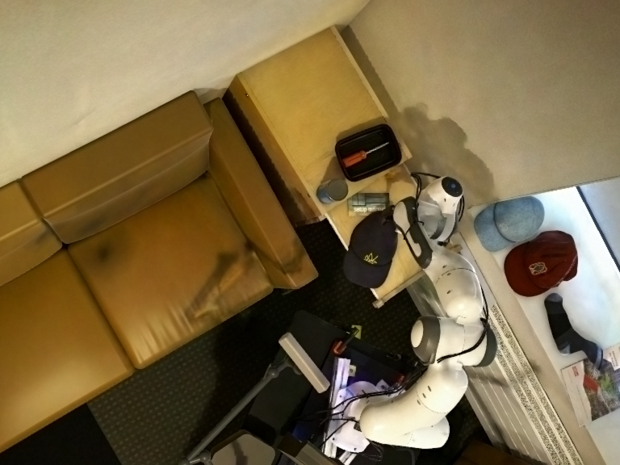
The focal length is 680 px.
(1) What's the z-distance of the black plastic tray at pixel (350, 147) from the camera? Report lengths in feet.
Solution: Maybe 7.7 feet.
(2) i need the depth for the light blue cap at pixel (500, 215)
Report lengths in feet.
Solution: That's 7.8 feet.
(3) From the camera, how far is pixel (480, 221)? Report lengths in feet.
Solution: Roughly 7.9 feet from the viewpoint.
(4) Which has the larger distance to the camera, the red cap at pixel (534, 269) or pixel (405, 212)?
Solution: the red cap at pixel (534, 269)
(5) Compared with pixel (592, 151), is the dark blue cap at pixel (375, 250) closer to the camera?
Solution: nope
